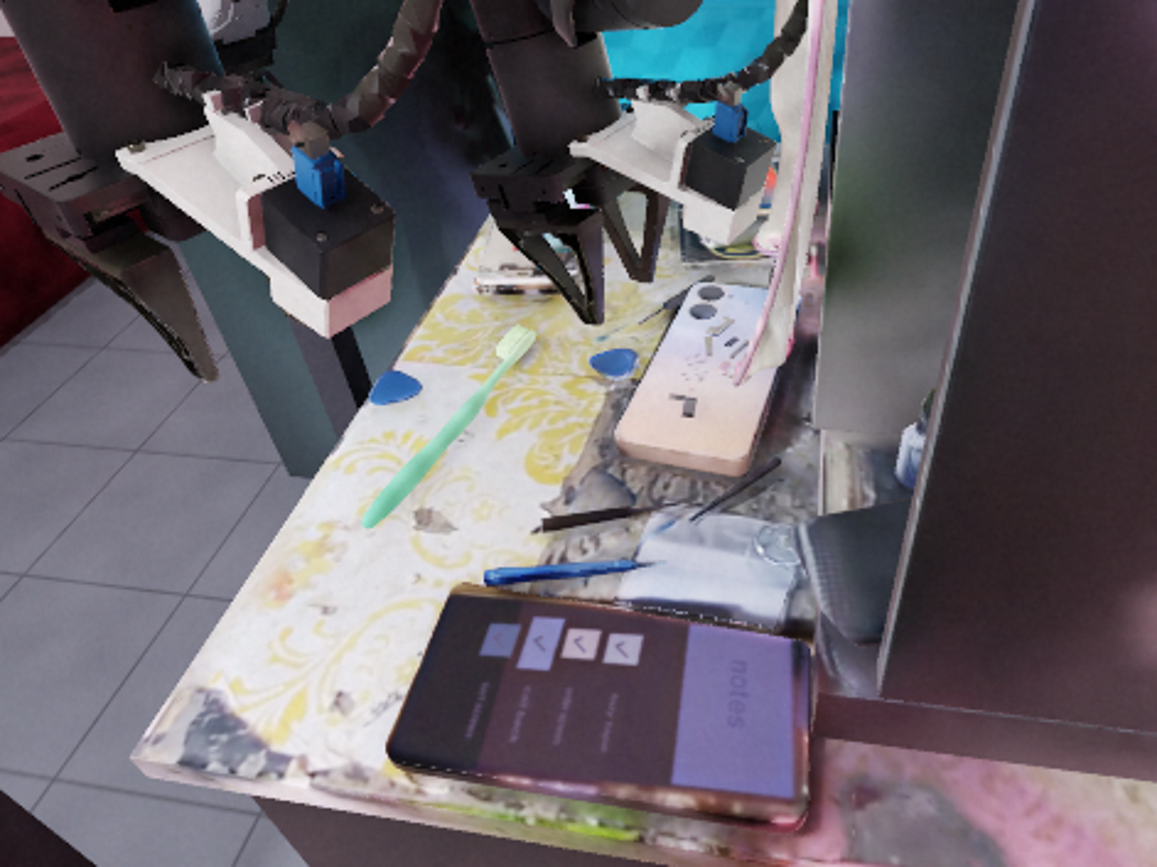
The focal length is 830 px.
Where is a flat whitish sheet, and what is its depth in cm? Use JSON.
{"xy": [728, 585], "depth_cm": 38.5}
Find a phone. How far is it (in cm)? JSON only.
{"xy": [598, 730], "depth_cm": 32.7}
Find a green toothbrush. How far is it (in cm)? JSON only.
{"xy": [416, 465], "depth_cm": 44.2}
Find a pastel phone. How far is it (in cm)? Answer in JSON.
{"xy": [681, 440], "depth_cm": 44.4}
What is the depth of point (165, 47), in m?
0.272
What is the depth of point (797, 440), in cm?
45.9
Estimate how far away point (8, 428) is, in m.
1.670
